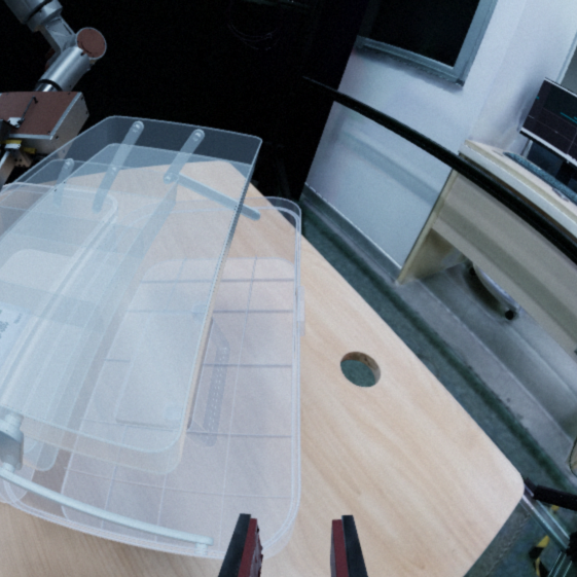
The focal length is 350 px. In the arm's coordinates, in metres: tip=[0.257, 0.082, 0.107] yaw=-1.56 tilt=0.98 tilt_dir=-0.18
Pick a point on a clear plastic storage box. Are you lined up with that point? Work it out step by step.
Clear plastic storage box: pixel (83, 362)
Where the gripper would land, going straight down: (253, 560)
Offset right in the image ≈ -0.091 m
Offset up in the image ≈ 0.057 m
Image right, in the arm's axes = (cos(yaw), sin(yaw)) = (cos(-1.56), sin(-1.56)) = (0.011, -1.000)
Image up, in the arm's axes = (-sin(yaw), cos(yaw)) = (1.000, 0.011)
Move = offset right * image right + offset up * image up = -0.091 * (0.011, -1.000) + 0.057 * (1.000, 0.011) = (0.056, 0.092) m
New position = tip + move = (0.257, 0.082) + (0.056, 0.092) = (0.313, 0.174) m
Distance to move = sqrt(0.056^2 + 0.092^2) = 0.108 m
Lined up (within 0.02 m)? 0.108 >= 0.02, so no
